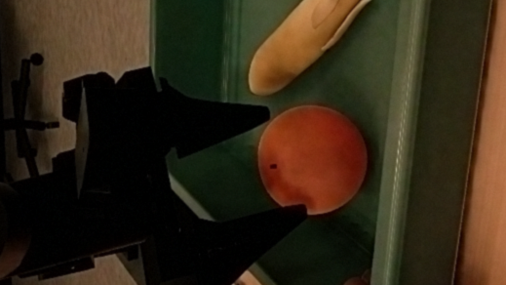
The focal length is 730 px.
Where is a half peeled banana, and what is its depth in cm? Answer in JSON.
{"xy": [317, 8], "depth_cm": 47.6}
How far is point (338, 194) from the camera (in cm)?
45.5
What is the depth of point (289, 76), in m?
0.530
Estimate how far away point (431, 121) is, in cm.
37.3
